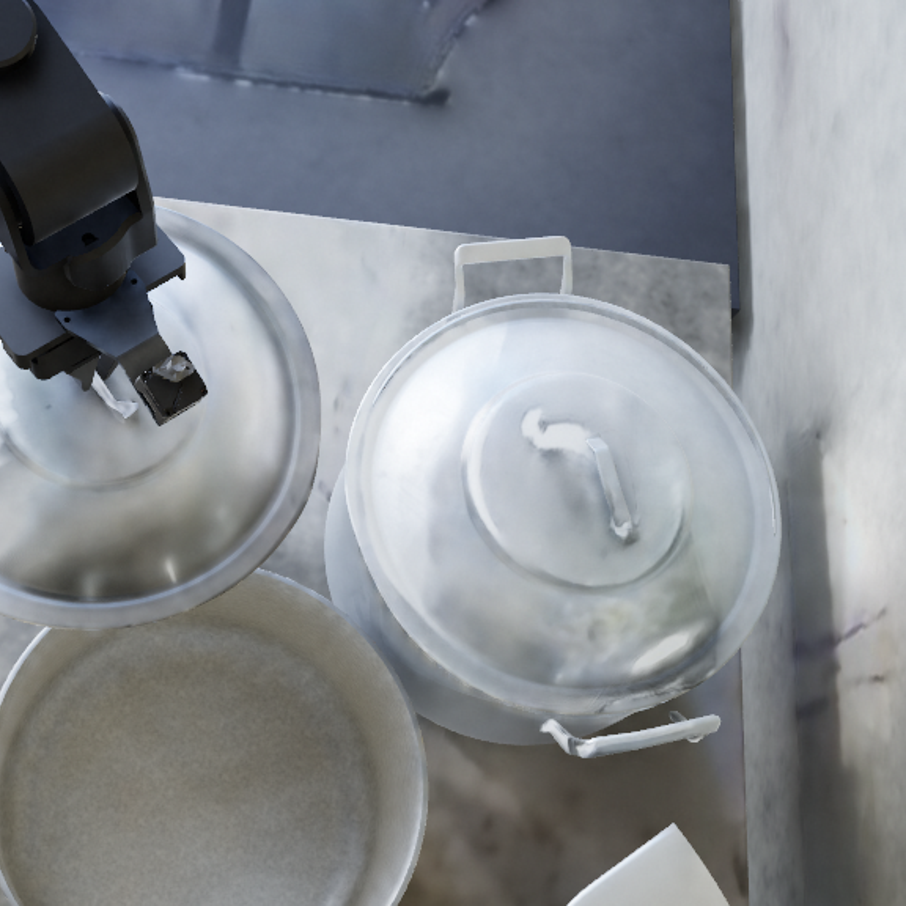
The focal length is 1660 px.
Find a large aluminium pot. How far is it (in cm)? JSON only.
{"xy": [343, 581], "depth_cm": 105.1}
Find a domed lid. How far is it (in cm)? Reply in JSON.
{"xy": [567, 494], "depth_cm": 97.3}
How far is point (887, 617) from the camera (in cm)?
117.9
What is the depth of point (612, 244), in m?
1.49
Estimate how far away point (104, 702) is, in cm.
112.8
